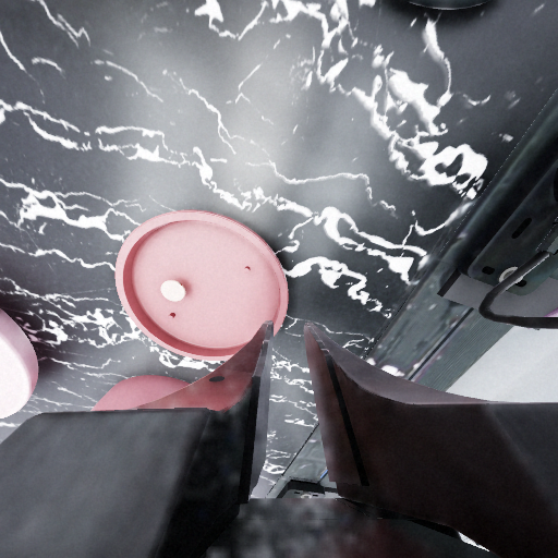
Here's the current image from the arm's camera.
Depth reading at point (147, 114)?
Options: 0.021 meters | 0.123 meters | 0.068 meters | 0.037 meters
0.123 meters
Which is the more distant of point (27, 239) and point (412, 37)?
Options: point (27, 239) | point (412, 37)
point (27, 239)
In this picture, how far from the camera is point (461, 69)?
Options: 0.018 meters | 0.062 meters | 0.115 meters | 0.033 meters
0.115 meters
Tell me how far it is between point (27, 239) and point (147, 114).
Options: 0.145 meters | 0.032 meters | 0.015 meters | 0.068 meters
0.145 meters
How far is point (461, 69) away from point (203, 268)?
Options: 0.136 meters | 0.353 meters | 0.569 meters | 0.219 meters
0.219 meters
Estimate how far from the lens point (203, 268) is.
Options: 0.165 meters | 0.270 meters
0.165 meters
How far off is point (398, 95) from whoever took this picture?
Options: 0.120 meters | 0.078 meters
0.120 meters
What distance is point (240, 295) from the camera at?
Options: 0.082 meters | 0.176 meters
0.176 meters
